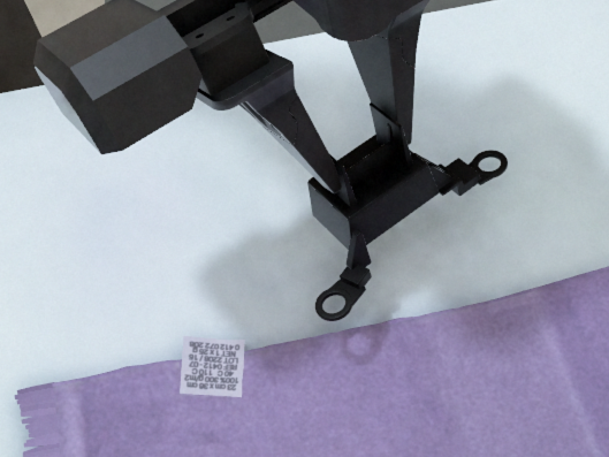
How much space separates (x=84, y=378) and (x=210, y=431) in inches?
2.38

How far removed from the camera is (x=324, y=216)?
0.371 meters

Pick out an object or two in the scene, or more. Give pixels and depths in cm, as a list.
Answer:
- small black bracket (370, 170): 35.6 cm

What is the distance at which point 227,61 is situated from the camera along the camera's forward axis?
0.948 ft

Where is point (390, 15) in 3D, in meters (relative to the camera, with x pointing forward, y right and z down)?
(0.247, 0.025, -0.060)

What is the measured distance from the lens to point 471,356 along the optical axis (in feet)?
1.249

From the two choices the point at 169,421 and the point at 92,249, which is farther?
the point at 92,249

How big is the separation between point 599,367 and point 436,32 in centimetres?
20.5

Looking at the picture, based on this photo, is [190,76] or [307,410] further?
[307,410]

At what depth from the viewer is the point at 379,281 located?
406mm

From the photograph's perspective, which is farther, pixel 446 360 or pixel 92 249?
pixel 92 249

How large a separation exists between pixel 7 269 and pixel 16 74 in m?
0.222

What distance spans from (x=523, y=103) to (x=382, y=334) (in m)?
0.152

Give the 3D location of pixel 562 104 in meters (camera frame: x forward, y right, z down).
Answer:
(0.448, 0.134, -0.065)

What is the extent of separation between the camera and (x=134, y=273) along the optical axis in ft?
1.364

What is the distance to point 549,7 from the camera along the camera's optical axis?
48.1 centimetres

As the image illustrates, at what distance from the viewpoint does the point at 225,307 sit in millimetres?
404

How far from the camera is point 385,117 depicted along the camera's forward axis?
349 mm
